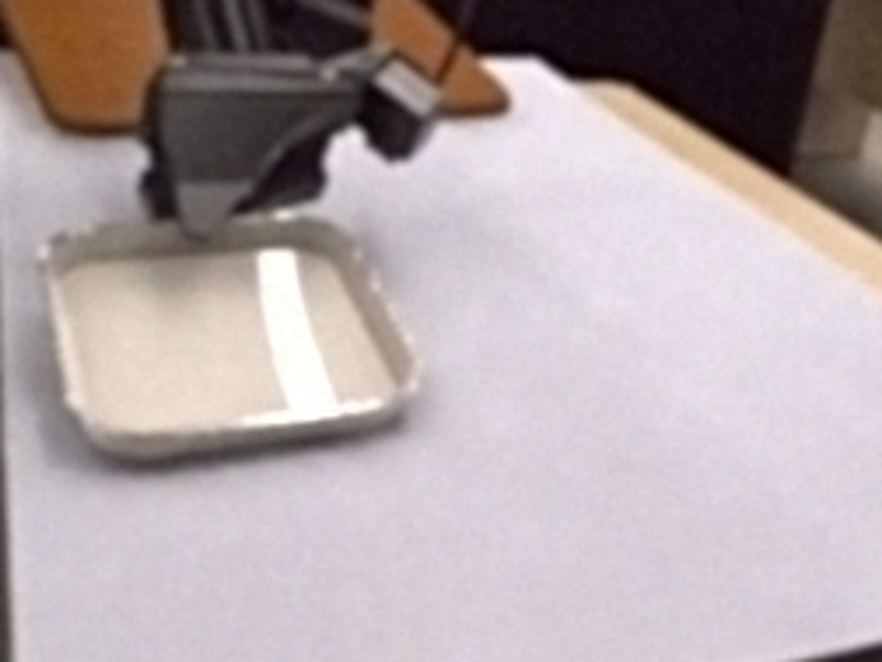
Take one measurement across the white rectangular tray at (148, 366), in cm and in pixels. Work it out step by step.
True size ≈ 15.1 cm
Edges: (56, 350), (388, 304)
Size in the image = sqrt((388 - 56)^2 + (350 - 304)^2) = 335 px
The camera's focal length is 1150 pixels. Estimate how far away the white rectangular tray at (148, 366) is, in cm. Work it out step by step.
Depth = focal length * true size / size in the image = 1150 * 15.1 / 335 = 51.8 cm
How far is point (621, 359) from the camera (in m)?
0.588
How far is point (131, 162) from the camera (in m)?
0.765
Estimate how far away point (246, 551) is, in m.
0.418
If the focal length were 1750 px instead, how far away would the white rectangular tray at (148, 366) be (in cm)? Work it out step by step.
Depth = focal length * true size / size in the image = 1750 * 15.1 / 335 = 78.9 cm
